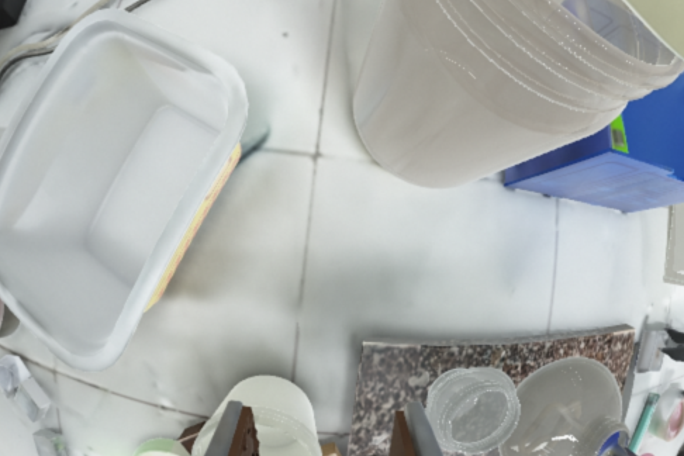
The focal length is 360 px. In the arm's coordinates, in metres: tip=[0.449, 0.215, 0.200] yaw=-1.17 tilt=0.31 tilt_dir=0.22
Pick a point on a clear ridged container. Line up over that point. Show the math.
Clear ridged container: pixel (490, 417)
Spot straight below the gripper: (315, 341)
Error right in the image ≈ 0.091 m
Error up in the image ≈ -0.043 m
Image right, in the arm's axes = (cos(yaw), sin(yaw)) = (cos(-1.17), sin(-1.17)) = (0.390, -0.921)
Image up, in the arm's axes = (-sin(yaw), cos(yaw)) = (0.921, 0.390)
Move = error right × image right + error up × image up = 0.091 × (0.390, -0.921) + (-0.043) × (0.921, 0.390) = (-0.004, -0.101) m
New position = tip + move = (0.449, 0.215) + (-0.004, -0.101) = (0.445, 0.114) m
Distance to move = √((-0.004)² + (-0.101)²) = 0.101 m
Lined up already (within 0.02 m)? 0.101 ≥ 0.02, so no
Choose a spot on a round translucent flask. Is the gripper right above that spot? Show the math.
Round translucent flask: pixel (569, 434)
Spot straight below the gripper: (315, 341)
Error right in the image ≈ 0.121 m
Error up in the image ≈ -0.046 m
Image right, in the arm's axes = (cos(yaw), sin(yaw)) = (cos(-1.17), sin(-1.17)) = (0.390, -0.921)
Image up, in the arm's axes = (-sin(yaw), cos(yaw)) = (0.921, 0.390)
Move = error right × image right + error up × image up = 0.121 × (0.390, -0.921) + (-0.046) × (0.921, 0.390) = (0.005, -0.129) m
New position = tip + move = (0.449, 0.215) + (0.005, -0.129) = (0.454, 0.086) m
Distance to move = √(0.005² + (-0.129)²) = 0.129 m
Lined up (within 0.02 m)? 0.129 ≥ 0.02, so no
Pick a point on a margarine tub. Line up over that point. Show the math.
Margarine tub: pixel (154, 123)
Spot straight below the gripper: (315, 341)
Error right in the image ≈ -0.096 m
Error up in the image ≈ 0.122 m
Image right, in the arm's axes = (cos(yaw), sin(yaw)) = (cos(-1.17), sin(-1.17)) = (0.390, -0.921)
Image up, in the arm's axes = (-sin(yaw), cos(yaw)) = (0.921, 0.390)
Move = error right × image right + error up × image up = -0.096 × (0.390, -0.921) + 0.122 × (0.921, 0.390) = (0.075, 0.136) m
New position = tip + move = (0.449, 0.215) + (0.075, 0.136) = (0.524, 0.351) m
Distance to move = √(0.075² + 0.136²) = 0.155 m
Lined up already (within 0.02 m)? 0.155 ≥ 0.02, so no
